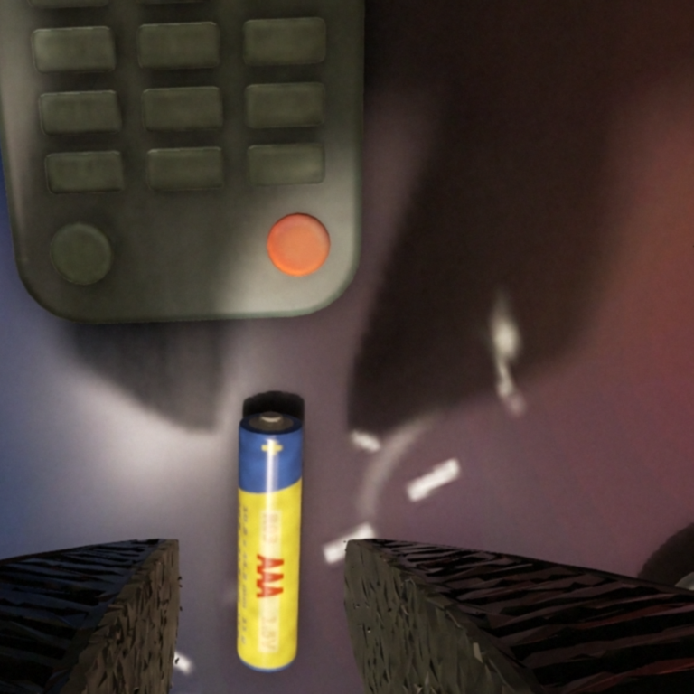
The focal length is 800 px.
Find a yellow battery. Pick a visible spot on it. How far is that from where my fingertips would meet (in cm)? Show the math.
Where the fingertips would meet: at (262, 577), depth ≈ 10.5 cm
Yellow battery: at (261, 616), depth ≈ 13.2 cm
Ahead = object depth − fingertip depth = 13.2 − 10.5 = 2.7 cm
Right of the fingertips ≈ 0.1 cm
Down from the fingertips ≈ 1.4 cm
Total distance = √(ahead² + right² + down²) = √(2.7² + 0.1² + 1.4²) = 3.0 cm
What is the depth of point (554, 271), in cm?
12.8
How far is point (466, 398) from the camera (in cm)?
13.3
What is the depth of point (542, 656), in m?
0.054
